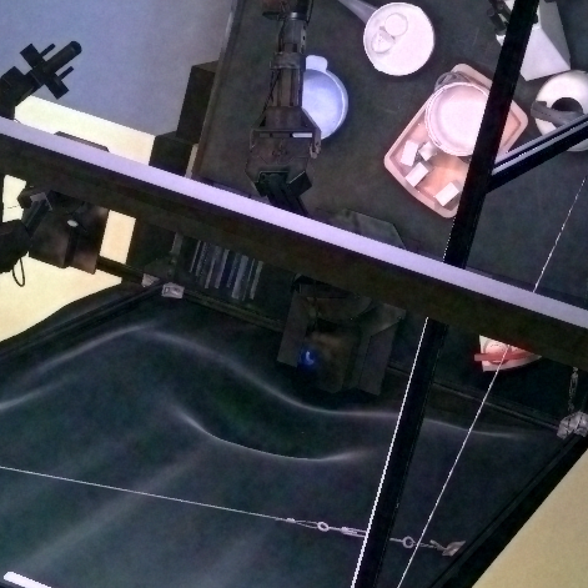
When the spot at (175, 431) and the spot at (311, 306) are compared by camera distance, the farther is the spot at (311, 306).
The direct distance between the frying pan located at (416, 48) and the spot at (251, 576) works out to 1.1 m.
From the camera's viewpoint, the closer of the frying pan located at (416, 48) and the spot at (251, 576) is the spot at (251, 576).
